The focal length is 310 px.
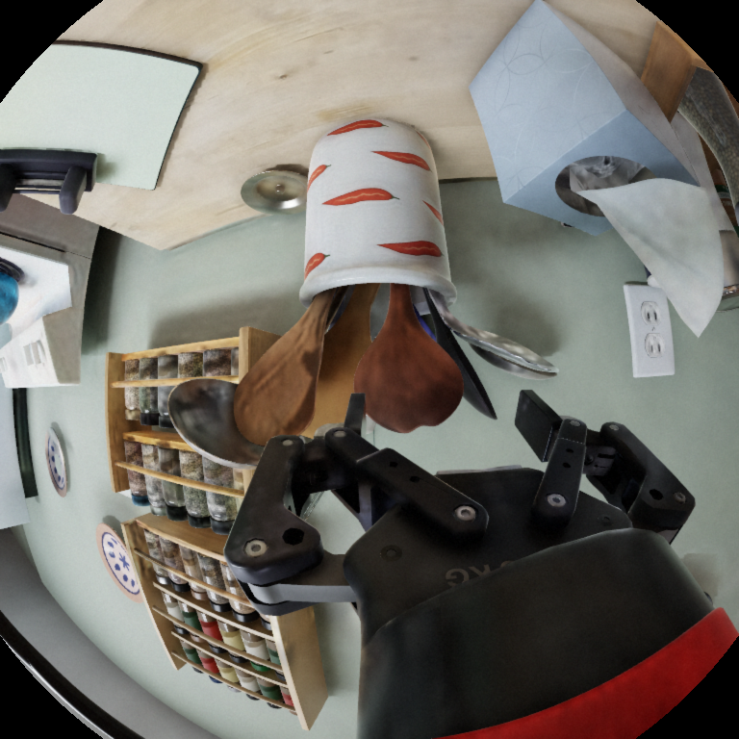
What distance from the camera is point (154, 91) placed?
0.468 ft

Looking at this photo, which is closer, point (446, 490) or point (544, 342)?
point (446, 490)

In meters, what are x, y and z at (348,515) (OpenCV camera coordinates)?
(-0.026, 0.182, 0.363)

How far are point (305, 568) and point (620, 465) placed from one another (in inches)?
4.99

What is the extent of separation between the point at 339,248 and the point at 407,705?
0.25 m

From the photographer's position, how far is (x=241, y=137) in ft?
0.79

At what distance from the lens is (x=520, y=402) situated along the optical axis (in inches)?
5.96

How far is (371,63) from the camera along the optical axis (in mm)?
165

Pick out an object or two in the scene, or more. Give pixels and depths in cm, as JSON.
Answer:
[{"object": "small round lid", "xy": [279, 189], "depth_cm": 32.9}, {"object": "dark wooden spoon", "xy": [405, 390], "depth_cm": 18.0}, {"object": "white utensil crock", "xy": [362, 220], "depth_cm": 22.3}, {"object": "pale green board", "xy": [151, 91], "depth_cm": 14.1}, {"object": "blue tissue box", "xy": [577, 116], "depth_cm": 10.1}, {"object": "wide wooden spoon", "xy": [288, 403], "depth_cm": 21.6}]

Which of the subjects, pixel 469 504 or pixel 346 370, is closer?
pixel 469 504

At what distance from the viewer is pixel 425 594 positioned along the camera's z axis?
53 mm

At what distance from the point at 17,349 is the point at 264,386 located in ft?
2.85

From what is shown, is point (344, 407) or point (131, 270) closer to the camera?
point (344, 407)

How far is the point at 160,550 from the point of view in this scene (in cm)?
38.5

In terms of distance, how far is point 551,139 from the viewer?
12.4 centimetres

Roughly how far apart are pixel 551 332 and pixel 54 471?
132.6 cm

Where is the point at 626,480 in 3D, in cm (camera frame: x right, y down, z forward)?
(9.7, 4.2, 8.5)

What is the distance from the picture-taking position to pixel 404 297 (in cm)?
22.1
